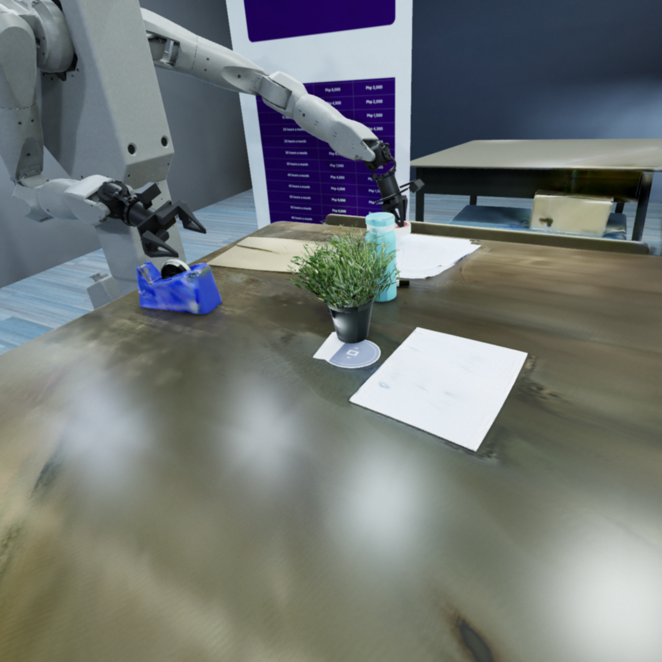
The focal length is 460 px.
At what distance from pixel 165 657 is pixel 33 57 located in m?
1.23

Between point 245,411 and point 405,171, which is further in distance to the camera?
point 405,171

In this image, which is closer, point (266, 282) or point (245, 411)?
point (245, 411)

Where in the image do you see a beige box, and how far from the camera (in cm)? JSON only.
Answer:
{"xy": [564, 216], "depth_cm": 218.1}

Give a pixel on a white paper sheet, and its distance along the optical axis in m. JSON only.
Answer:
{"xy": [416, 380], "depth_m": 0.800}

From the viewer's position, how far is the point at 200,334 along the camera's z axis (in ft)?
3.33

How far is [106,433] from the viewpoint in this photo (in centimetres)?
74.8

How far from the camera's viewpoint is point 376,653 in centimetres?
43.8

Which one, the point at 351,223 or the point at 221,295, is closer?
the point at 221,295

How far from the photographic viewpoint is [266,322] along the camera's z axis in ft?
3.41

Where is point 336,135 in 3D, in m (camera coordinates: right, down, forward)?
(0.018, -0.588, 1.369)

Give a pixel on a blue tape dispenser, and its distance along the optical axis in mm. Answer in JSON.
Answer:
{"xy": [152, 289], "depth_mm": 1115}

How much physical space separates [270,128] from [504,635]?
202.2 cm

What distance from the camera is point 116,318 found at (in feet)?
3.67

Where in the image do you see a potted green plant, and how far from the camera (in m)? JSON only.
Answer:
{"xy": [355, 310], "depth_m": 0.871}

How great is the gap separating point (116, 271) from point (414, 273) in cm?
91.7

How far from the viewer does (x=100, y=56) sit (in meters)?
1.08

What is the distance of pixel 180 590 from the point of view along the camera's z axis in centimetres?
50.7

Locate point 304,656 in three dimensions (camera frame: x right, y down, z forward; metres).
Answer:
(-0.026, 0.314, 0.441)

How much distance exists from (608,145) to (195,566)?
2.81 m

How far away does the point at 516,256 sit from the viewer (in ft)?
4.12
